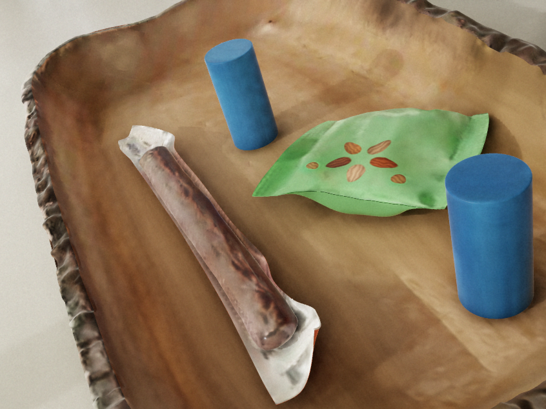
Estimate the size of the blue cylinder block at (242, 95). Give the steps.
Real size ≈ 6.6 cm
Edge pixels: (225, 42), (260, 148)
Apparent size = √((260 - 225)² + (148 - 42)²) = 112 px
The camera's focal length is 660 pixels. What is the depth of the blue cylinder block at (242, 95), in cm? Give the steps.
Depth = focal length · real size / apparent size = 660 · 6.6 / 112 = 38.9 cm
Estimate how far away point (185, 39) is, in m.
0.537
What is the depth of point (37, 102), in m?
0.455
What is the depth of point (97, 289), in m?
0.300
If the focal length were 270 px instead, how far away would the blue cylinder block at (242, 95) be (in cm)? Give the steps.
Depth = focal length · real size / apparent size = 270 · 6.6 / 112 = 15.9 cm
